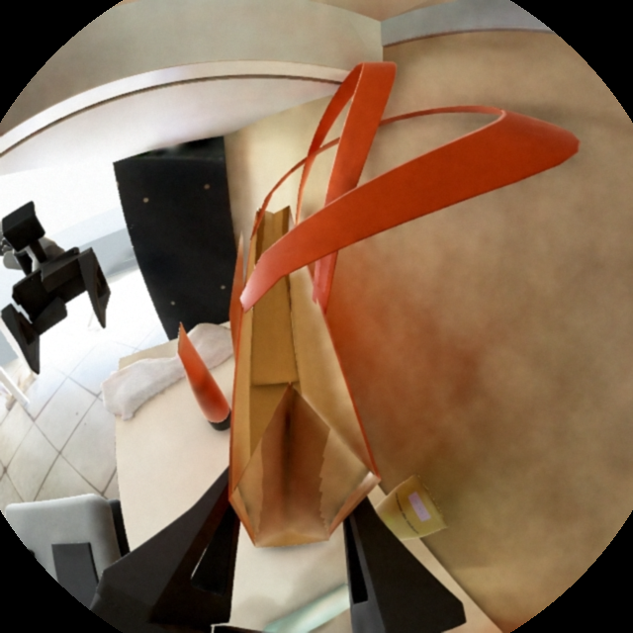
the yellow cosmetic tube at [409, 501] camera depth (inches) = 4.6
the paper gift bag at [305, 425] distance from lens (inches) = 2.3
z offset the point at [219, 250] from the point at [136, 172] (inches) = 6.9
the point at [358, 573] depth (from camera) (inches) = 2.4
deeper object, the point at [284, 419] vs the point at [439, 517] = point at [439, 517]
